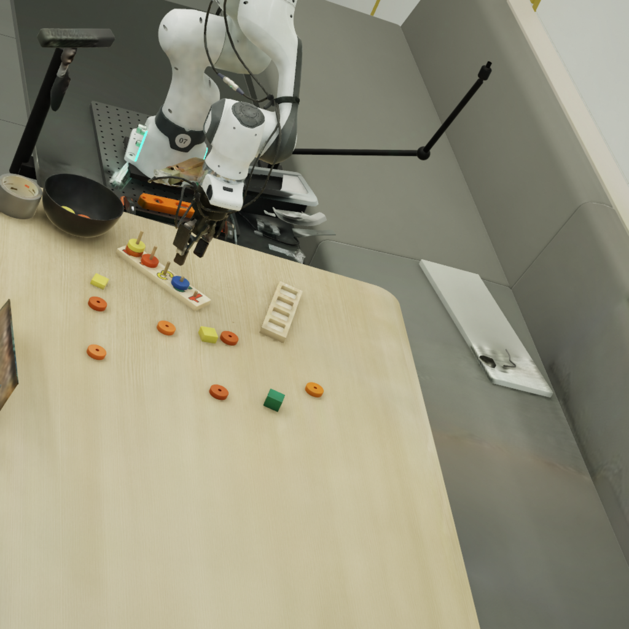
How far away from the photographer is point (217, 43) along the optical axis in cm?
467.1

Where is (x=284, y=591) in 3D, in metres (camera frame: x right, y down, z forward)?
(-0.051, 0.474, 3.748)

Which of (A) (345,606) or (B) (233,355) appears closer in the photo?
(A) (345,606)

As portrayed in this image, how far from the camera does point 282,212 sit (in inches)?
194.81

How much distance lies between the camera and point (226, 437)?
13.361 feet

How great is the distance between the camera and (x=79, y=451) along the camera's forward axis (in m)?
3.855

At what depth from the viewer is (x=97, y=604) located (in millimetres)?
3529

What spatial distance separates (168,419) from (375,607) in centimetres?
54.2

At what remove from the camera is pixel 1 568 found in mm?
3509

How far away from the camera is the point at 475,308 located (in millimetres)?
5379

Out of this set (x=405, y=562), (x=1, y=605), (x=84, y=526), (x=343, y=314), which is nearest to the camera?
(x=1, y=605)

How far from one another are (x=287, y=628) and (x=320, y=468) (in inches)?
19.83

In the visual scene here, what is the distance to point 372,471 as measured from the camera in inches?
164.10

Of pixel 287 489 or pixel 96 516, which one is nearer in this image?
pixel 96 516

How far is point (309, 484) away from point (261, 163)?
130.5 centimetres

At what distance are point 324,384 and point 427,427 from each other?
0.736ft

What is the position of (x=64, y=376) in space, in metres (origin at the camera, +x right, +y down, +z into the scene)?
(-0.460, 0.113, 4.030)
